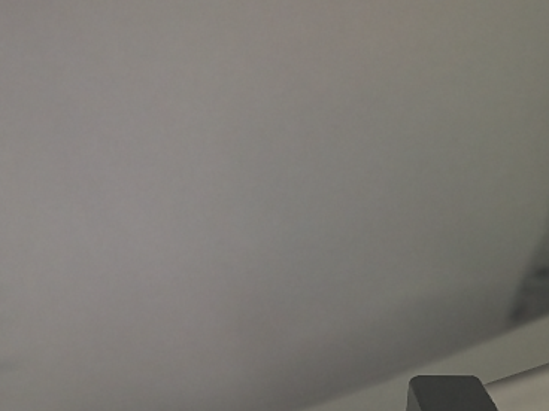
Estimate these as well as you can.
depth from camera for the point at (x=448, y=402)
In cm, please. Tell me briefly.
About 11.1cm.

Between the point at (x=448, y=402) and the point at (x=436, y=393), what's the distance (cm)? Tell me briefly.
That's roughly 0.2cm.

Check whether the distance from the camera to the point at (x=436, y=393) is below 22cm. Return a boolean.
true

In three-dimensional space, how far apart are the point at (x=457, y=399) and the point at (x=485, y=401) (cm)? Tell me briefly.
I get 0.3cm.

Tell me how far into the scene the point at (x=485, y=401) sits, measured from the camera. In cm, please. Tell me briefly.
Roughly 11.2cm.

